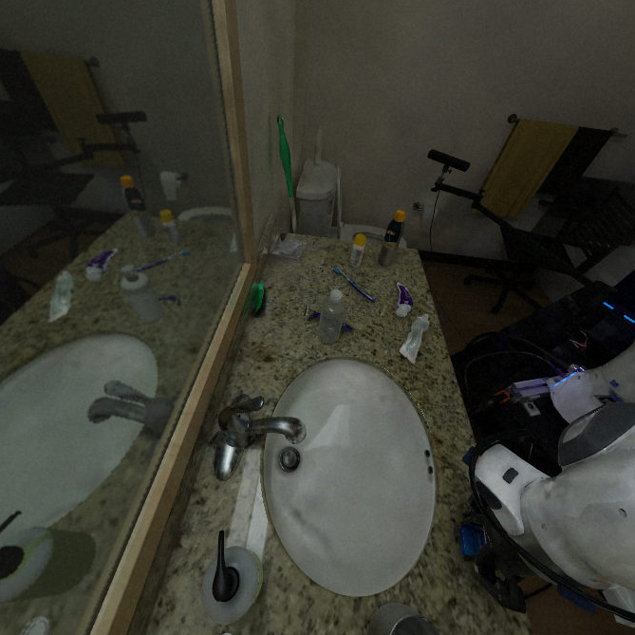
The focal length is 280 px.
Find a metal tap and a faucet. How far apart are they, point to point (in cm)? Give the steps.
Metal tap: pixel (234, 447), depth: about 51.8 cm
Faucet: pixel (231, 420), depth: about 46.8 cm
Difference across the image: about 7.4 cm
Depth difference = 51.8 - 46.8 = 5.0 cm
Straight-line distance = sqrt(difference across the image^2 + depth difference^2) = sqrt(7.4^2 + 5.0^2) = 8.9 cm
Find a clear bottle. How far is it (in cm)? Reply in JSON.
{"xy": [335, 321], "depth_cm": 65.4}
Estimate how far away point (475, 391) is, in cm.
80.0
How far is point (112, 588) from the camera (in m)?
0.299
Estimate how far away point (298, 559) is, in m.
0.504
